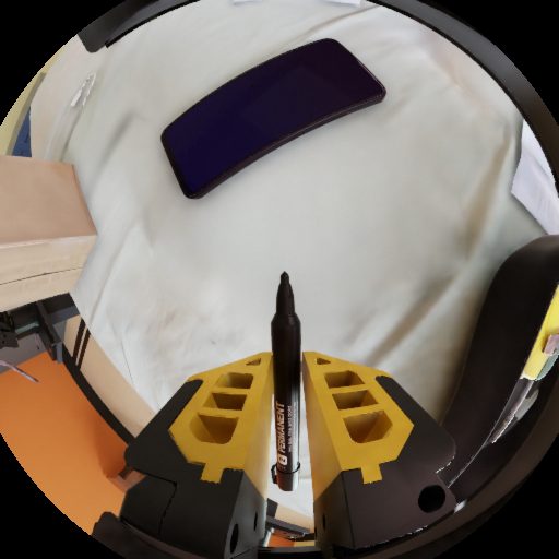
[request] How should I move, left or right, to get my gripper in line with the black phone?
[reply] Left.
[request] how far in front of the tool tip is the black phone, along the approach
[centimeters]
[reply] About 9.7 cm.
